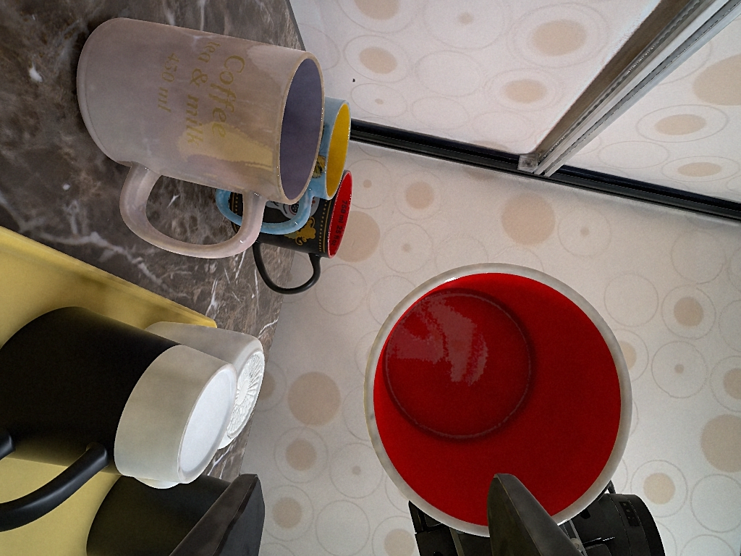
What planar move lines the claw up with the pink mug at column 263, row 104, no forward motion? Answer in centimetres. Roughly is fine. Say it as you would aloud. left by six centimetres and up by nine centimetres
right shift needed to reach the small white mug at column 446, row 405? yes
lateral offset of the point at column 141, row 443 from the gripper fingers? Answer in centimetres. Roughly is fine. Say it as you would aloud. left by twelve centimetres
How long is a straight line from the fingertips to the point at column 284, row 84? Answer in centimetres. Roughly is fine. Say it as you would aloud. nineteen centimetres
